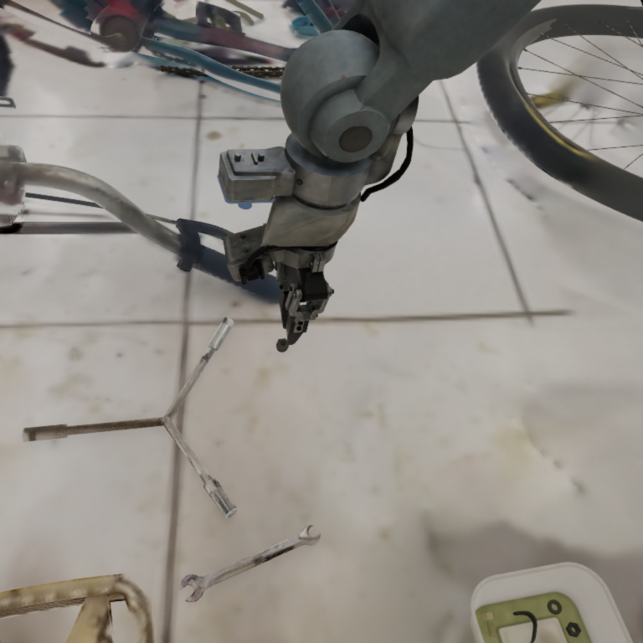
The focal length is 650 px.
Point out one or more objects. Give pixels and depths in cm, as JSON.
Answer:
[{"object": "bicycle wheel", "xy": [496, 79], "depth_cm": 102.9}, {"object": "silver wrench", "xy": [275, 550], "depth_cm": 61.4}]

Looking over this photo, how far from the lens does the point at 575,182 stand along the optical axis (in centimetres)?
94.9

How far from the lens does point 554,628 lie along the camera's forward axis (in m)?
0.58

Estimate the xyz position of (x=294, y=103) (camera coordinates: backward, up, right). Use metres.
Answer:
(-0.490, 0.166, -0.021)

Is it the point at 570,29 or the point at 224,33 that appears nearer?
the point at 224,33

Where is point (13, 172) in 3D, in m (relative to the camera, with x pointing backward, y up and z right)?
(-0.626, 0.144, -0.298)

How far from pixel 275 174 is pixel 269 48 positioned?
0.64 m

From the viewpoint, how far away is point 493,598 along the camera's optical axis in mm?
590

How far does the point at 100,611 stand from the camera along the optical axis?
251 mm

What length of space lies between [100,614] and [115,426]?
1.468 ft

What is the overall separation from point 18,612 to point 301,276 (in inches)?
16.52

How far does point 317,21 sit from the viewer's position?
1098 mm

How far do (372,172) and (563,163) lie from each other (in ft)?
1.67

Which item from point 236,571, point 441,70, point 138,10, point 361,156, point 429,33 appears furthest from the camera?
point 138,10

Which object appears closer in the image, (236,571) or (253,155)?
(253,155)

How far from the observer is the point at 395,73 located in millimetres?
457

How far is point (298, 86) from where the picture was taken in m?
0.48

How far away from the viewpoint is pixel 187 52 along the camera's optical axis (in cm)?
97.8
